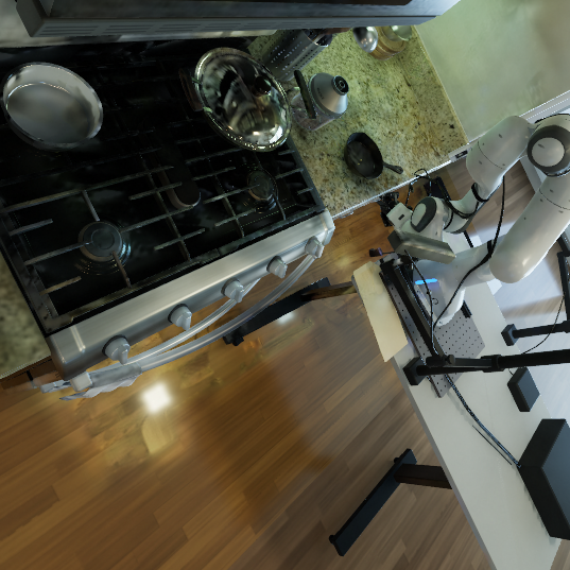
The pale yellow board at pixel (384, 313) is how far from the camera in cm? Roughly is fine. 142 cm
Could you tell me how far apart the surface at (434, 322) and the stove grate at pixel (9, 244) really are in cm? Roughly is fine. 118 cm
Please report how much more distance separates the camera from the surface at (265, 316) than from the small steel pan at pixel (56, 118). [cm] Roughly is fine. 120 cm
